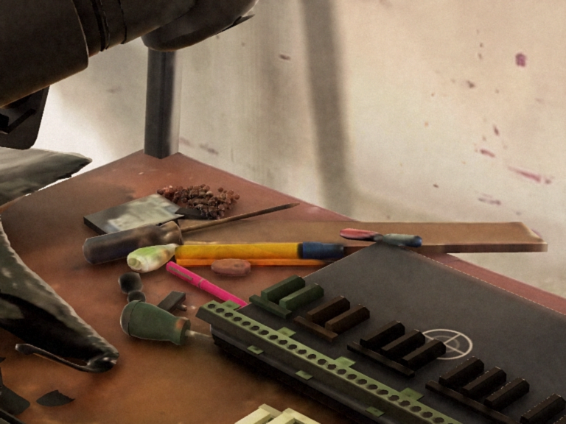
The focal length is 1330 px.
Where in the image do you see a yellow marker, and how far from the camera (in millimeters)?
(261, 250), 1346 millimeters

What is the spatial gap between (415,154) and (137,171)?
326mm

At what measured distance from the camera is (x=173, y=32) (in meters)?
0.721

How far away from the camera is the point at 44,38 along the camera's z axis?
2.119 ft

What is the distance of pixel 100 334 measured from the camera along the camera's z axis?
4.032 ft

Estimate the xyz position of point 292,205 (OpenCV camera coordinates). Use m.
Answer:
(0.010, -0.008, 1.440)

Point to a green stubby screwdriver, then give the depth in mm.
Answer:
(133, 322), 1204 mm

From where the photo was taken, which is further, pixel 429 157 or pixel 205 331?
pixel 429 157

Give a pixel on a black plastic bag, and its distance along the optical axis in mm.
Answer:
(33, 299), 1214 mm

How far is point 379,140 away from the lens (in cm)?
156.9

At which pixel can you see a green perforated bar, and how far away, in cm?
(327,369), 111.1 cm

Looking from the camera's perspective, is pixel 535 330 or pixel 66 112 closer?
pixel 535 330

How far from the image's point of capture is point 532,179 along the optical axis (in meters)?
1.446

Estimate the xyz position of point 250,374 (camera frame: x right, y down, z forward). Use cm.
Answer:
(-2.8, 14.2, 116.6)

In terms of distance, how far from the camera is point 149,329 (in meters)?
1.202

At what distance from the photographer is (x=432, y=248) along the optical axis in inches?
53.84

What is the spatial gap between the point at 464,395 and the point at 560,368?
102mm

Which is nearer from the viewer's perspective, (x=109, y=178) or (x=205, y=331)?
(x=205, y=331)

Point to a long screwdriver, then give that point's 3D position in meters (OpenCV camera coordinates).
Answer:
(133,241), at (-0.152, 0.030, 1.354)

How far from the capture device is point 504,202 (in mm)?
1481

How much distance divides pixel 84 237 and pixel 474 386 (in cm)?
50.8

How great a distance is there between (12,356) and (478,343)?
16.33 inches
